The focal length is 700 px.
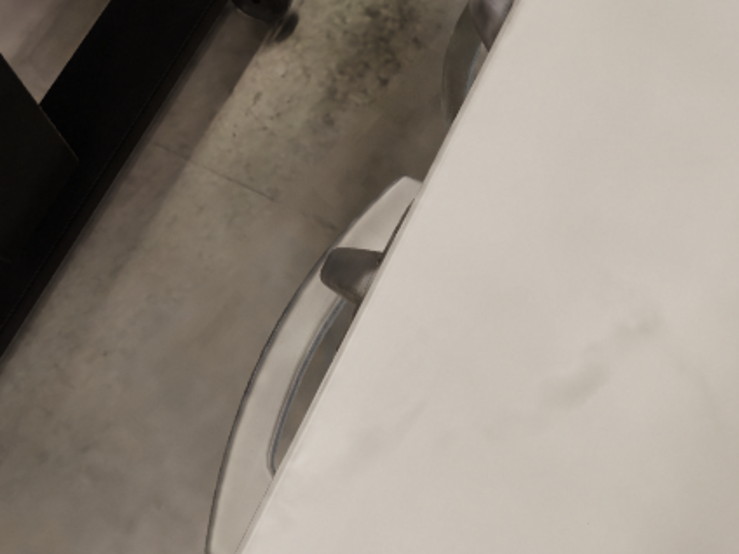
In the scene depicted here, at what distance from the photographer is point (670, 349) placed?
0.09 m

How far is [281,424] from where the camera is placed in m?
0.19

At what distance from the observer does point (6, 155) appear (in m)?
0.38

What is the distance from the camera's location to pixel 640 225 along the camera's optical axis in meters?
0.09

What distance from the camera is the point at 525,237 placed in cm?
8.8

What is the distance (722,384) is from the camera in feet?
0.28

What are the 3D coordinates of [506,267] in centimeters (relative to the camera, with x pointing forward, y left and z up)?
(8.7, -1.6, 0.1)

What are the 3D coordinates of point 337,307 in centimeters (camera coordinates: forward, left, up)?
(20.1, 1.0, -0.9)

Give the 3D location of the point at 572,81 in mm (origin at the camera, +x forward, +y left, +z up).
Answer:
(95, -26, 26)

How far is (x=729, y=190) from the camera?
92mm

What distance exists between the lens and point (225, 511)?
0.594 feet

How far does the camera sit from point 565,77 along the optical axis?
0.10m

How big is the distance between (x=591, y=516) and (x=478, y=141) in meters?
0.05
